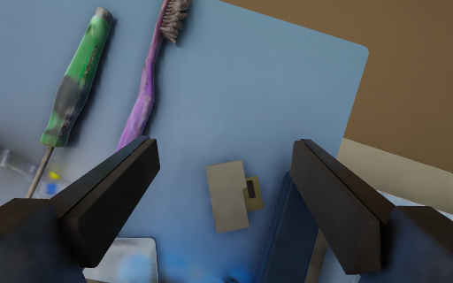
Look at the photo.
**How wide is the beige rectangular block at column 222, row 183, for grasping purposes?**
32 mm

